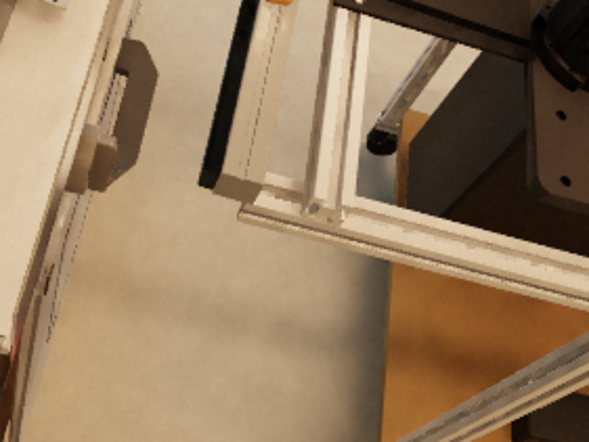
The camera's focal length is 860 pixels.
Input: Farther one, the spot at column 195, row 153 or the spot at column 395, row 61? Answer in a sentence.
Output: The spot at column 395, row 61 lies farther out.
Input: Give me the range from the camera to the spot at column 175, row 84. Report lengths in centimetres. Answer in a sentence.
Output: Its depth is about 108.5 cm.
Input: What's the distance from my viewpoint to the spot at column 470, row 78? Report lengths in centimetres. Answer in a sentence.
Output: The camera is 89.5 cm from the spot at column 470, row 78.
